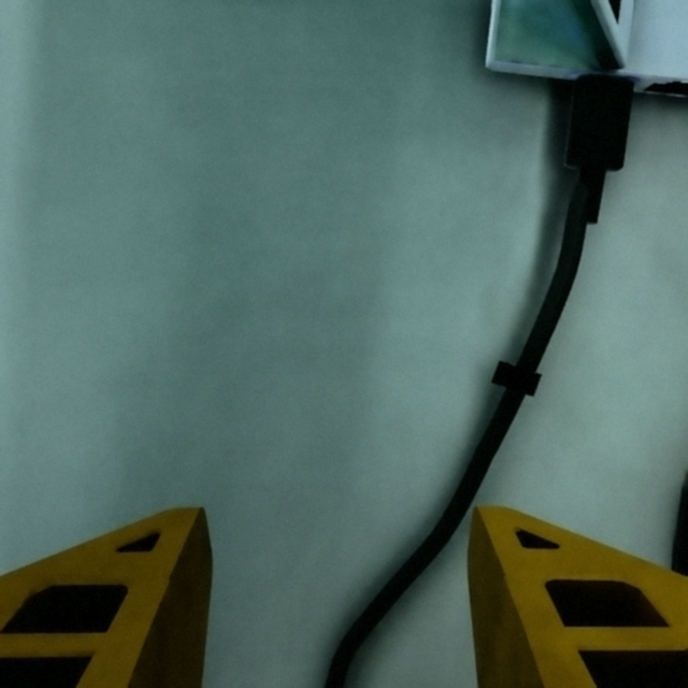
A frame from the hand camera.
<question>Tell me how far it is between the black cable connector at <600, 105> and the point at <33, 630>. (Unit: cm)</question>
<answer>It comes to 16.8 cm.</answer>
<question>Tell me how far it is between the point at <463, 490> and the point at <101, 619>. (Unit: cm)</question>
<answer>It comes to 13.0 cm.</answer>
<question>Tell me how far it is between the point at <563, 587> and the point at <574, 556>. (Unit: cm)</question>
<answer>It comes to 0.5 cm.</answer>
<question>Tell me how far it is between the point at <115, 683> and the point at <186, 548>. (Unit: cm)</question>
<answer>It comes to 2.7 cm.</answer>
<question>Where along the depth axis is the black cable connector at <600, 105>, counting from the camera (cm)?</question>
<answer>The depth is 17.6 cm.</answer>
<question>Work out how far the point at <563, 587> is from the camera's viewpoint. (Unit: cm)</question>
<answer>8.0 cm.</answer>
